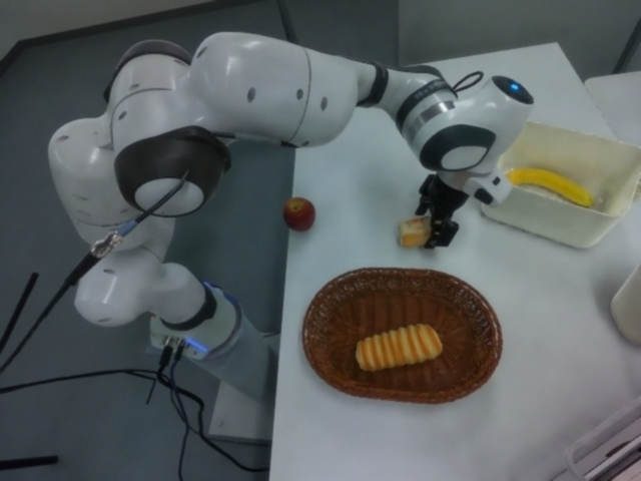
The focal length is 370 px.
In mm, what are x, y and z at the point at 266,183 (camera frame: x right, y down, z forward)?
(-304, -321, 2106)

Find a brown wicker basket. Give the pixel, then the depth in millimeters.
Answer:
(388,308), 758 millimeters

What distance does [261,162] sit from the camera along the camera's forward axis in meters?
2.21

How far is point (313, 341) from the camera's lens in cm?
71.2

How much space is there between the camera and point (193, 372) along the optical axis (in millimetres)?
1566

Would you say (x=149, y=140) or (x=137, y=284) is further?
(x=137, y=284)

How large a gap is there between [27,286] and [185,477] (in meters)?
1.30

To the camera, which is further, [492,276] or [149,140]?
[492,276]

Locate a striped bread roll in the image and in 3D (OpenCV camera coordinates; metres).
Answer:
[427,347], at (0.189, 0.189, 0.659)

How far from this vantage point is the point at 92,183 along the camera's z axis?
42.6 cm

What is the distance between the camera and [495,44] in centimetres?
170.3

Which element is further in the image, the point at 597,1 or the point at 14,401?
the point at 14,401

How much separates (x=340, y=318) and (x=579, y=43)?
172.1 centimetres

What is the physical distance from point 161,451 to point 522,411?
1.34m

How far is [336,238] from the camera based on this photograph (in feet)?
2.89

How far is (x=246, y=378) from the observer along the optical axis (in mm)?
1109

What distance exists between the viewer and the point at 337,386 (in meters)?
0.63

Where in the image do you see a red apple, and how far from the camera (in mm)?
(303, 211), 853 mm

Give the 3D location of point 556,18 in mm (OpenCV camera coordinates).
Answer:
(992, -933, 1562)

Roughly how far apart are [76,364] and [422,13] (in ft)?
7.29

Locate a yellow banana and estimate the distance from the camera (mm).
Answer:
(562, 186), 811 mm
